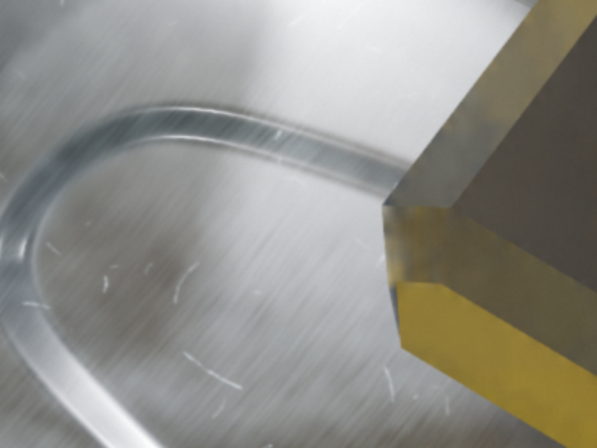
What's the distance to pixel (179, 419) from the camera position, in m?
0.55
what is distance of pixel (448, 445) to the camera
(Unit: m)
0.55
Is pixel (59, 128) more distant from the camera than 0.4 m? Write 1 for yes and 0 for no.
1
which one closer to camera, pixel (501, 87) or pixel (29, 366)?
pixel (501, 87)
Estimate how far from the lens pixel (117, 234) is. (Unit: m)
0.57
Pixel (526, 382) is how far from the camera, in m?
0.44
